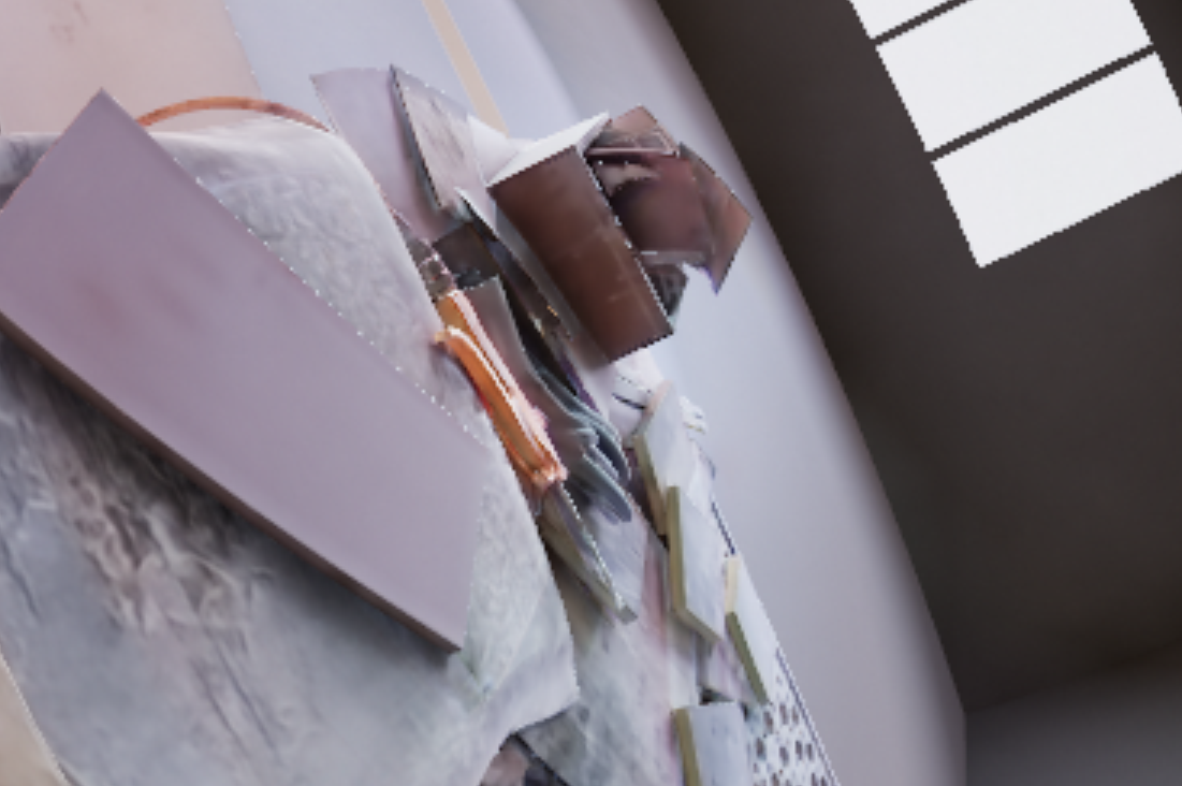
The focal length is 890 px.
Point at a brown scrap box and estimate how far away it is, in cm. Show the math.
Position in the image: (623, 185)
Edges: (563, 132), (682, 291)
Size in the image = √((682 - 563)² + (291 - 132)²) = 199 px
True size ≈ 17.5 cm
Depth = focal length · true size / size in the image = 890 · 17.5 / 199 = 78.3 cm
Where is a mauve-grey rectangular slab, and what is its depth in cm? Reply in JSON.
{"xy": [407, 504], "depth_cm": 40.5}
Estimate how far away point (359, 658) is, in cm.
35.3
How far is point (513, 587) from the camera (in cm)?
46.6
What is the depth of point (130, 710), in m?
0.26
